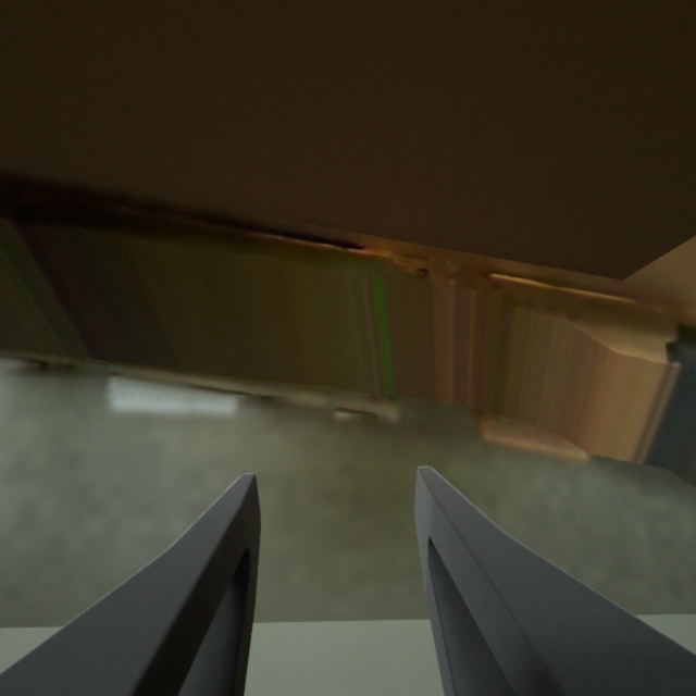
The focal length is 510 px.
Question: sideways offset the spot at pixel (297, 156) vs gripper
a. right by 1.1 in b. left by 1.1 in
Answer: b

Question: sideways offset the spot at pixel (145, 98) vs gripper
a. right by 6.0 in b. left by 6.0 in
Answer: b

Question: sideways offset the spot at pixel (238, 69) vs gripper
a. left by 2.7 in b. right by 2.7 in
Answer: a

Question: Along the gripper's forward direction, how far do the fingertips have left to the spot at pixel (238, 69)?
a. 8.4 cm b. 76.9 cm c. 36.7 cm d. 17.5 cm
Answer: c

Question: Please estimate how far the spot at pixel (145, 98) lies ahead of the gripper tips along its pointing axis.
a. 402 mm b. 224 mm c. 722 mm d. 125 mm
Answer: a

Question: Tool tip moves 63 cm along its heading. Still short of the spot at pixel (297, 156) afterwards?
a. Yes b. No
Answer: b

